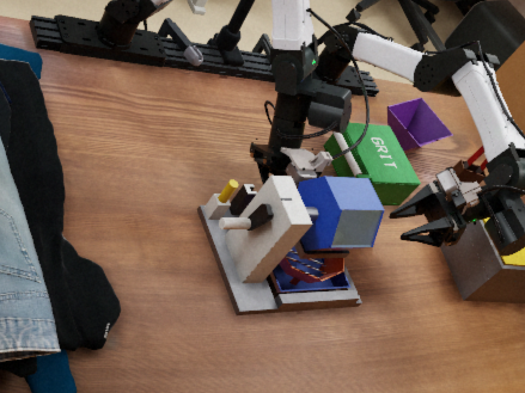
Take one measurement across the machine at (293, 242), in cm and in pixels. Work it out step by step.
Real size ~ 26.4 cm
Opposite edges: (211, 249), (375, 236)
Apparent size = sqrt((375 - 211)**2 + (249 - 236)**2) = 165 px
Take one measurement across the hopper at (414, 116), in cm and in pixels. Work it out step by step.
Real size ~ 10.4 cm
Opposite edges: (408, 100), (426, 144)
Apparent size = sqrt((426 - 408)**2 + (144 - 100)**2) = 48 px
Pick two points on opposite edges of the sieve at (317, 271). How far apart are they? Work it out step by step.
Real size ~ 9.8 cm
Opposite edges: (283, 270), (340, 272)
Apparent size = sqrt((340 - 283)**2 + (272 - 270)**2) = 57 px
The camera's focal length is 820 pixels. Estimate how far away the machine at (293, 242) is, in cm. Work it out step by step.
Depth = focal length * real size / apparent size = 820 * 26.4 / 165 = 131.2 cm
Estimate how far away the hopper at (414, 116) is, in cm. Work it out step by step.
Depth = focal length * real size / apparent size = 820 * 10.4 / 48 = 177.7 cm
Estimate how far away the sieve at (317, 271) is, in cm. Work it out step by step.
Depth = focal length * real size / apparent size = 820 * 9.8 / 57 = 141.0 cm
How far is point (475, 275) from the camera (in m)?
1.575
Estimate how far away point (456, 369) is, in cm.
147.2
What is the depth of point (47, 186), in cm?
121.5
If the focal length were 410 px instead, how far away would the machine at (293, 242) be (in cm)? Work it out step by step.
Depth = focal length * real size / apparent size = 410 * 26.4 / 165 = 65.6 cm
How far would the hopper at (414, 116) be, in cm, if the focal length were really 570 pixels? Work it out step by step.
Depth = focal length * real size / apparent size = 570 * 10.4 / 48 = 123.5 cm
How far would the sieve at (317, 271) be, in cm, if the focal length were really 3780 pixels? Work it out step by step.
Depth = focal length * real size / apparent size = 3780 * 9.8 / 57 = 649.9 cm
